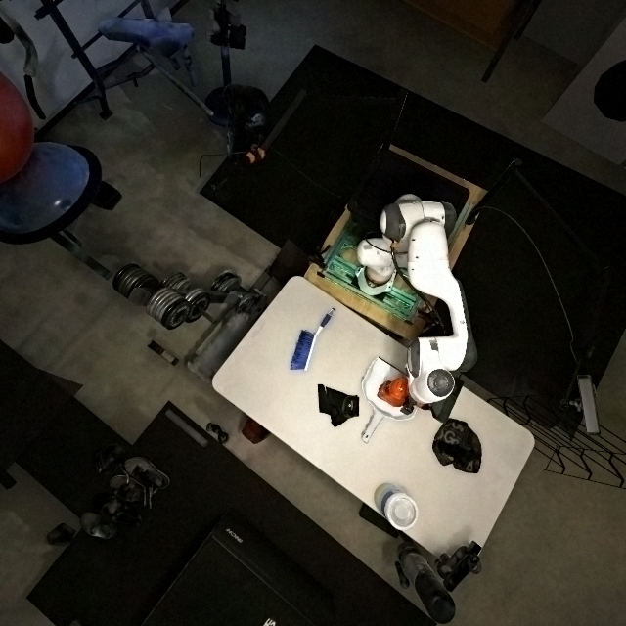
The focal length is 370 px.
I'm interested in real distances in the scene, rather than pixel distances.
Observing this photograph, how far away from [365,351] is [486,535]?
819 mm

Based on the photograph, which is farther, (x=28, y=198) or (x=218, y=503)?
(x=218, y=503)

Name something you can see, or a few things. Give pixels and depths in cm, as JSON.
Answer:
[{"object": "weight plates", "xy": [199, 309], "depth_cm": 163.1}, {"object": "wipes canister", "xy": [383, 491], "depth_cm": 133.6}, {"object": "vacuum cleaner", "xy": [416, 561], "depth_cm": 128.8}]

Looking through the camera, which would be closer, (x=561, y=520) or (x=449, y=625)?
(x=449, y=625)

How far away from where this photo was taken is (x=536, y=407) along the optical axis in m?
2.375

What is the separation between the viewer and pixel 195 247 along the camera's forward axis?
260.0cm

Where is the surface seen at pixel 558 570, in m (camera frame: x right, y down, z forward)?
(1.423, 1.491, 2.144)

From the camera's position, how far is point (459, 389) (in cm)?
111.8

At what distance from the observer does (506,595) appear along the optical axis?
6.901ft

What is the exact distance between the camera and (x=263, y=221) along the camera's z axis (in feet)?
8.728

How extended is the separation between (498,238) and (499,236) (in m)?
0.018

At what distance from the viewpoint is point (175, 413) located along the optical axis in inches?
90.41

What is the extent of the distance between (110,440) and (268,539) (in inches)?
43.80

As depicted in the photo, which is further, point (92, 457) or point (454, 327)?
point (92, 457)

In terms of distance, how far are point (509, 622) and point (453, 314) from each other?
213.4 cm

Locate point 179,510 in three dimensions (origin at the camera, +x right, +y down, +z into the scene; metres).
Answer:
(-0.777, 1.147, 2.156)

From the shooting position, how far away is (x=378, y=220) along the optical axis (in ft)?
5.448

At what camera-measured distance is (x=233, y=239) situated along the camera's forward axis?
262.7 cm
